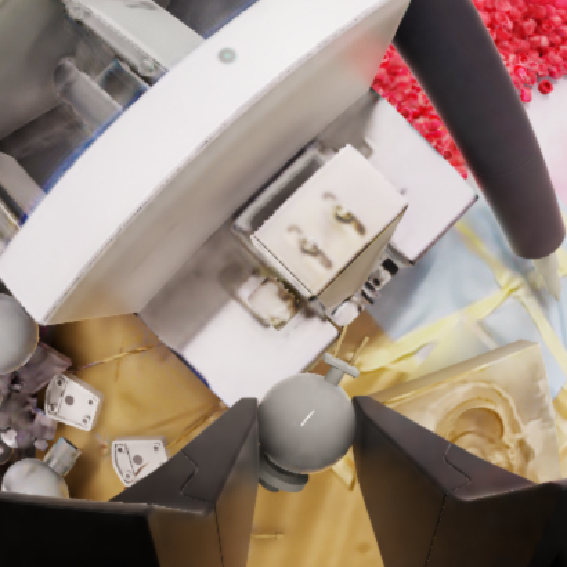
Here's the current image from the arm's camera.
is the white machine near [166, 109] further away than 4cm from cam
Answer yes or no.
Answer:
yes
is the surface at [273, 42] further away than 4cm from cam
Answer yes or no.
Answer:
yes
is the surface at [60, 281] further away than 20cm from cam
Answer yes or no.
Answer:
no
